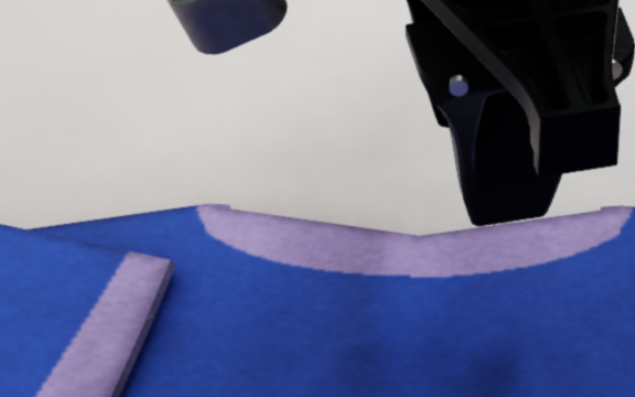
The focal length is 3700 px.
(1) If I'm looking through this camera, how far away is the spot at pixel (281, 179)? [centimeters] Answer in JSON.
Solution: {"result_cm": 107.8}
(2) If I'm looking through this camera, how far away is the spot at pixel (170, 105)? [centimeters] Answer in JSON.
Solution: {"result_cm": 112.4}
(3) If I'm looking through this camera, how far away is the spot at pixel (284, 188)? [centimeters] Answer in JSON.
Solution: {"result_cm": 107.3}
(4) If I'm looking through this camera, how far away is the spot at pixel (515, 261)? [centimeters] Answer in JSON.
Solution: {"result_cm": 101.7}
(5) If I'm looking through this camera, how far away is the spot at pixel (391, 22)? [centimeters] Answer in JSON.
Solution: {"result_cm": 116.9}
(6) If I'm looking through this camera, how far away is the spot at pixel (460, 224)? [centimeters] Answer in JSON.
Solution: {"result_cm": 104.8}
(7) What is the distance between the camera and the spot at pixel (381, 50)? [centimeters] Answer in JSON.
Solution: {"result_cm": 115.1}
